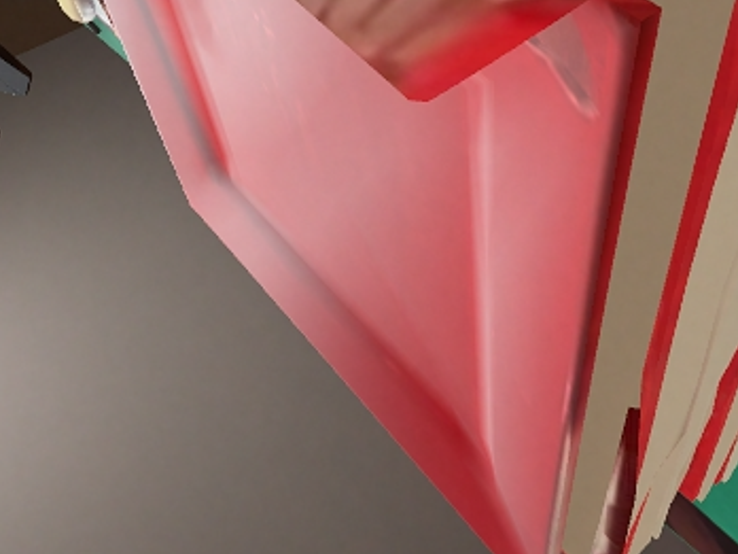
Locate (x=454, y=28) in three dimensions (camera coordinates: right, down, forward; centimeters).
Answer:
(1.1, -3.1, 10.1)

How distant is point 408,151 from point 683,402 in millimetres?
85

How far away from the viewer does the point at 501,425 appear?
0.735 feet

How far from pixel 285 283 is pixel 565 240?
0.23 meters

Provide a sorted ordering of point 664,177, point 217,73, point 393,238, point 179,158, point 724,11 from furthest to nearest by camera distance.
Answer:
point 179,158
point 217,73
point 393,238
point 664,177
point 724,11

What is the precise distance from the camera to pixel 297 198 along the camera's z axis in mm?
298

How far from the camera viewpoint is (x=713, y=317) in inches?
5.75

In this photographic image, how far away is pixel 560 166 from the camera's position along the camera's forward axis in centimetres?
12.1

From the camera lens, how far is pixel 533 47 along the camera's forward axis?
0.368 feet

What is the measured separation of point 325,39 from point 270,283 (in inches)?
7.17

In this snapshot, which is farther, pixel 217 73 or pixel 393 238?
pixel 217 73

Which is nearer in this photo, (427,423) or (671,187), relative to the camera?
(671,187)

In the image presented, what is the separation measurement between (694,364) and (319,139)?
0.422 ft

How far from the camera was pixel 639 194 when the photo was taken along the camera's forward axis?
135mm

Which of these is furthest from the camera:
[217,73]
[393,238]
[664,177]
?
[217,73]

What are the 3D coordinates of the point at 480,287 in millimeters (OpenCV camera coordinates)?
(27, 3, 198)

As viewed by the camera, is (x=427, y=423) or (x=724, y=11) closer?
(x=724, y=11)

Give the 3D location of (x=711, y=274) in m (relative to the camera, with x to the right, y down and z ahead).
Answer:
(0.062, 0.000, 0.141)

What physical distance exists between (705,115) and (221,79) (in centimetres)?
21.2

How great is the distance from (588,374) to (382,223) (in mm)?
98

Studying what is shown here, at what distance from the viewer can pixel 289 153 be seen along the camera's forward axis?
0.28 meters

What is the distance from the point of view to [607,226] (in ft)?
0.38

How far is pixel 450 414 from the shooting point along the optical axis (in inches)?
11.17
